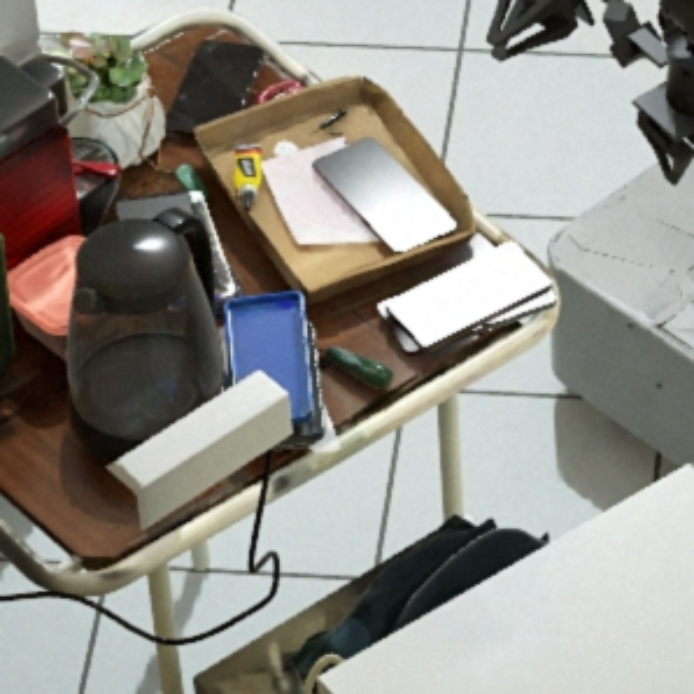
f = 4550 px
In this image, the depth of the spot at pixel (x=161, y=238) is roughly 4.24 m.
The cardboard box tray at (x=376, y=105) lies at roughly 4.68 m from the camera.
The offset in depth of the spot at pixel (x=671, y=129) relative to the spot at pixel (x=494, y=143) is -1.46 m.
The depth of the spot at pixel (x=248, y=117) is 4.65 m.
